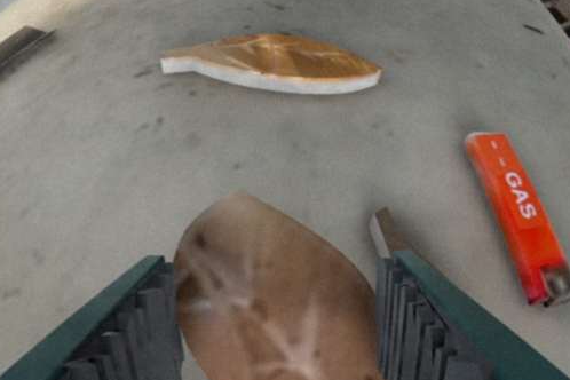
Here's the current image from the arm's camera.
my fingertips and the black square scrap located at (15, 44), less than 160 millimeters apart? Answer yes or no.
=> no
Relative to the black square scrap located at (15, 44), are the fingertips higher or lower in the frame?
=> lower
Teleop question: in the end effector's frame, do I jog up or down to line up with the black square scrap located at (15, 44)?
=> up
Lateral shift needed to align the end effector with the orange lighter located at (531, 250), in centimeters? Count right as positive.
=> +9.5
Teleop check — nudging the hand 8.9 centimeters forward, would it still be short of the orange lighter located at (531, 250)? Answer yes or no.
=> no
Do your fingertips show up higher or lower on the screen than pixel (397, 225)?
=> lower
